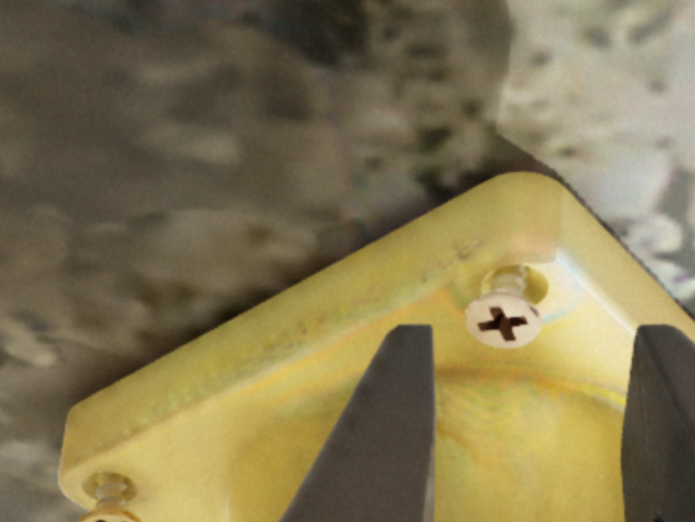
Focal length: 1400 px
Please tell me the depth of the screw at pixel (518, 323) as seen from the camera.
Answer: About 5 inches
Estimate how far from the lens the point at (529, 203) is.
Answer: About 5 inches
If I'm looking through this camera, how far away is the point at (85, 455)?
Answer: About 6 inches
